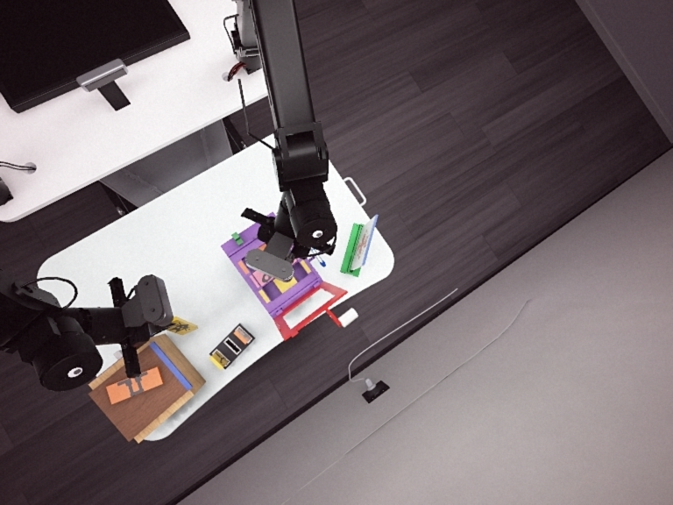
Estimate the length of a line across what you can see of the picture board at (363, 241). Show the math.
Actual size ≈ 11.9 cm
Opposite edges: (357, 268), (370, 219)
Size in pixels = sqrt((370 - 357)^2 + (268 - 219)^2) = 51 px
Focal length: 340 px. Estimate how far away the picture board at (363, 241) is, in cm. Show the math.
Distance from the camera = focal length * actual size / size in pixels = 340 * 11.9 / 51 = 79.3 cm
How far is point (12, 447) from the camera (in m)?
1.241
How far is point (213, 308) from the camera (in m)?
0.803
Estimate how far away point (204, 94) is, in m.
0.789
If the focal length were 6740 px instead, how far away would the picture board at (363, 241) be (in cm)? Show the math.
Distance from the camera = focal length * actual size / size in pixels = 6740 * 11.9 / 51 = 1572.7 cm
